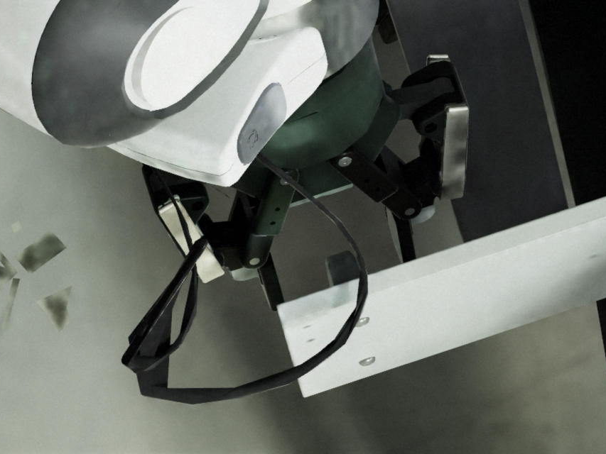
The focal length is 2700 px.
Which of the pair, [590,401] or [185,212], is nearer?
[185,212]

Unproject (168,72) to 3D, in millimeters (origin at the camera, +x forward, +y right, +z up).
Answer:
(938, -47, 54)

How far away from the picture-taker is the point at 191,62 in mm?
947

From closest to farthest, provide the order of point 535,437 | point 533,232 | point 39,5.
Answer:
point 39,5, point 533,232, point 535,437

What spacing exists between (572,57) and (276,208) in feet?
1.308

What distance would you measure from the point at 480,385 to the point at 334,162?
0.801 m

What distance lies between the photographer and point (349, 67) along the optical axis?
1.068 m

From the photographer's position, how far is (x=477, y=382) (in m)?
1.910

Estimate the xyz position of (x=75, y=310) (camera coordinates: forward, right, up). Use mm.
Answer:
(1927, -162, -60)

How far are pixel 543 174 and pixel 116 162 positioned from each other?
719 mm

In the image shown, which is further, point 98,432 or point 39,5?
point 98,432

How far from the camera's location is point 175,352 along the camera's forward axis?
1.919m

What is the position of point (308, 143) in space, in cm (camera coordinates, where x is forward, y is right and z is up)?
(108.4, 0.2, 3.4)

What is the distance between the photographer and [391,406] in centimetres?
190.8

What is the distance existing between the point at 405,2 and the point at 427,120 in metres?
0.179

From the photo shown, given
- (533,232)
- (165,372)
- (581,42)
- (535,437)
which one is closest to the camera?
(165,372)

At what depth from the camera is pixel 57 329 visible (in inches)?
75.75

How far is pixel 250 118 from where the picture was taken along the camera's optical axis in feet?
3.329

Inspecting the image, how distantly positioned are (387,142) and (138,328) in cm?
92.9

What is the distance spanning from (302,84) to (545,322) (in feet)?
2.977

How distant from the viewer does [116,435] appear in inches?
75.11

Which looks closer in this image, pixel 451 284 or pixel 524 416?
pixel 451 284

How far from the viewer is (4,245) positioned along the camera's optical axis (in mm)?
1938
